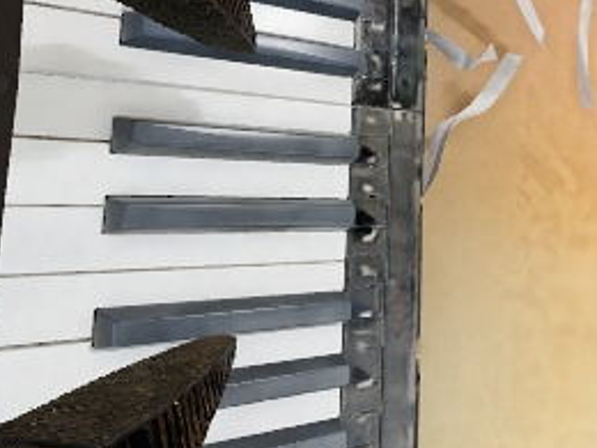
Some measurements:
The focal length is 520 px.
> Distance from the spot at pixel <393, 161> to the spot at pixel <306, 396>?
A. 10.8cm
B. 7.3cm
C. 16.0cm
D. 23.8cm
A. 10.8cm
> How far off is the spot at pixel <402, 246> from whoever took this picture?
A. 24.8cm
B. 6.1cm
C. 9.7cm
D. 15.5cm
A. 24.8cm
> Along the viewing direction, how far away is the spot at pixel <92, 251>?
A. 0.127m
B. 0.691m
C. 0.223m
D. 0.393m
C. 0.223m
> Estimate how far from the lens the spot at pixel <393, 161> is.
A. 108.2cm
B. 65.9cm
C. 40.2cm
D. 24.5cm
D. 24.5cm
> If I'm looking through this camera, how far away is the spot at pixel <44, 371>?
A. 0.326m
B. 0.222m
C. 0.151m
B. 0.222m
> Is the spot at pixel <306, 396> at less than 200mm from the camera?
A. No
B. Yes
A. No
